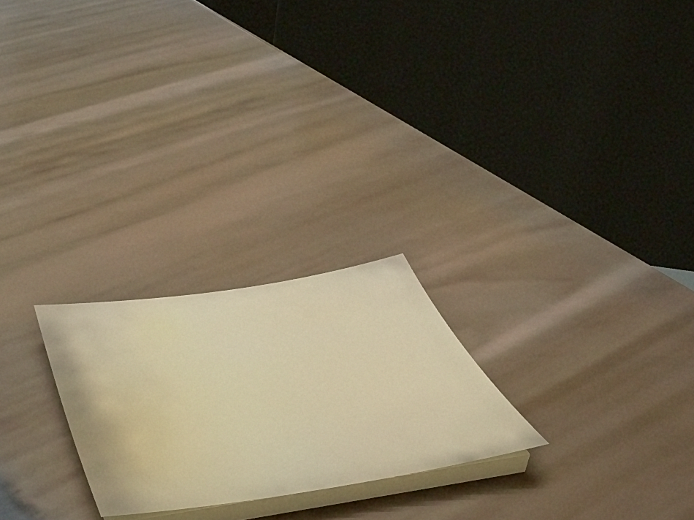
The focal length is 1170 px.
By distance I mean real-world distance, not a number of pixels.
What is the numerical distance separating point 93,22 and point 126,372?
0.227 metres

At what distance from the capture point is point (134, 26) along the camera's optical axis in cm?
47.7

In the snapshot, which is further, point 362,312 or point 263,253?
point 263,253

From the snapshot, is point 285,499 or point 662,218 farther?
point 662,218

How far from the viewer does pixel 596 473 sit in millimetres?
294

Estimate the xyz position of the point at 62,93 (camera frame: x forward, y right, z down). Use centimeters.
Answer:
(42.3, -10.3, -6.0)

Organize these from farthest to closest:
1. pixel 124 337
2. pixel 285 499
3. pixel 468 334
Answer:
1. pixel 468 334
2. pixel 124 337
3. pixel 285 499

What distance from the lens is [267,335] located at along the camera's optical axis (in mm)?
310

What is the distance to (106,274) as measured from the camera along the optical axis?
337mm

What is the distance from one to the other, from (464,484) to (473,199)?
0.136 meters

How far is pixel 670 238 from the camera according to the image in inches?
68.43

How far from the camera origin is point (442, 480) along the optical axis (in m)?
0.281

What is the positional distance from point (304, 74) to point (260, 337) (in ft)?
0.584

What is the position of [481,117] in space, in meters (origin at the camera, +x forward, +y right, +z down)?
(1.925, 0.220, -0.233)

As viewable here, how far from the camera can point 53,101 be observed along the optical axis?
1.368ft

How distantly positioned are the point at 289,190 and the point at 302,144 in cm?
3.2

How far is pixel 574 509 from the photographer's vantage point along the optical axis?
282 millimetres

